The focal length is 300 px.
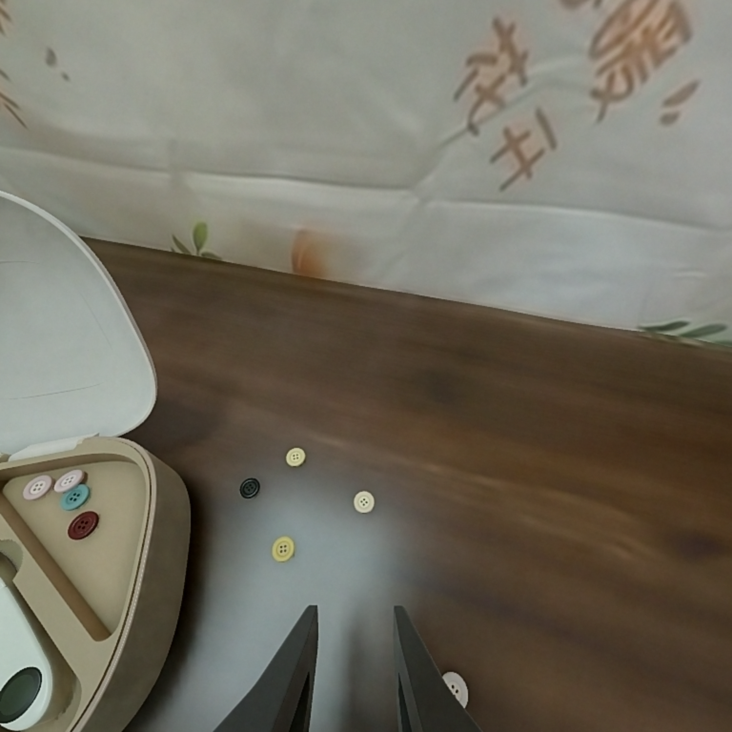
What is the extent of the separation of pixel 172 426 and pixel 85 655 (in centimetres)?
11.8

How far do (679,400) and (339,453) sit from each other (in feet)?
0.760

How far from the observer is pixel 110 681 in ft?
0.317

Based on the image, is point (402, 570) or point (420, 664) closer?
point (420, 664)

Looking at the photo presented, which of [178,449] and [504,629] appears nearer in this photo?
[504,629]

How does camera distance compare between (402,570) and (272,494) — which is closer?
(402,570)

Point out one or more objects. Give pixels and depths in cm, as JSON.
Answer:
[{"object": "pink button", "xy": [34, 490], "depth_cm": 14.0}, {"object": "dark red button", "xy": [90, 518], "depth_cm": 13.1}, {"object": "light blue button", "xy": [83, 491], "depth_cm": 13.8}]

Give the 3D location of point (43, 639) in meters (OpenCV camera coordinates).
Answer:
(-0.110, 0.093, 0.103)

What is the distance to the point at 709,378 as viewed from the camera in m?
0.218

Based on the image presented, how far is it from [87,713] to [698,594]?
0.245 meters

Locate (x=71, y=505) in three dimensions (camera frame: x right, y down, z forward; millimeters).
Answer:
(-130, 62, 134)

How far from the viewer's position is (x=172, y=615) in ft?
0.418

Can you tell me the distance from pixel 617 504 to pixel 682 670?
0.065 m

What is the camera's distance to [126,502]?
0.137 meters

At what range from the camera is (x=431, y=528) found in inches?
6.30

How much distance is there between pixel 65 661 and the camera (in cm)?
10.3

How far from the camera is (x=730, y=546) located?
0.154 metres

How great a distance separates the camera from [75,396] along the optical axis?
160 millimetres
